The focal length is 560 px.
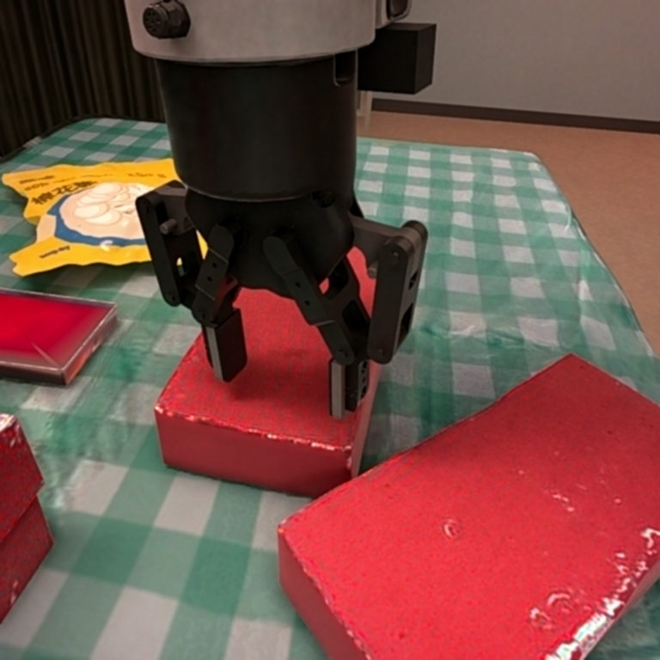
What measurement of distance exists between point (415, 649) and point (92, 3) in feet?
3.50

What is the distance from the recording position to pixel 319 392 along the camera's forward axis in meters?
0.33

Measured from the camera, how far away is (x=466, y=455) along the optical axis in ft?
0.97

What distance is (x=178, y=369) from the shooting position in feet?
1.11

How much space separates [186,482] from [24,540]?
0.09m

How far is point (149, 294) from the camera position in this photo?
19.19 inches

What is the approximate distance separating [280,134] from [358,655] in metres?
0.20

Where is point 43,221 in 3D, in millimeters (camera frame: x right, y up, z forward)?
(-264, 100, 520)

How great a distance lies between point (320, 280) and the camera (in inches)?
9.67

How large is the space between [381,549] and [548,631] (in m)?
0.07

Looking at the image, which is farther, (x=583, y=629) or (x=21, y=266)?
(x=21, y=266)

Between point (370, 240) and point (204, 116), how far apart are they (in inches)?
3.07

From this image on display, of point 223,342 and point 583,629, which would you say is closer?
point 583,629

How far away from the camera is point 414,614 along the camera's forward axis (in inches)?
8.89

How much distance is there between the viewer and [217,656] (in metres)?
0.26

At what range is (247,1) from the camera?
16.5 centimetres

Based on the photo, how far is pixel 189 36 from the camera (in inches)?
6.78

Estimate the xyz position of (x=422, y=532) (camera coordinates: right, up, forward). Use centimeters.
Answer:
(4.2, -9.2, 25.7)

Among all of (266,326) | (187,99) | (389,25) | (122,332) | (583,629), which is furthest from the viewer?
(122,332)

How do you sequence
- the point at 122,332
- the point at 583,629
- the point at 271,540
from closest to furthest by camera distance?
the point at 583,629, the point at 271,540, the point at 122,332

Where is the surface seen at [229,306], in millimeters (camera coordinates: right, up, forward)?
(-53, 12, 298)

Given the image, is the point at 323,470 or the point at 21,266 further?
the point at 21,266

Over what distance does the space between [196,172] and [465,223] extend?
484 millimetres
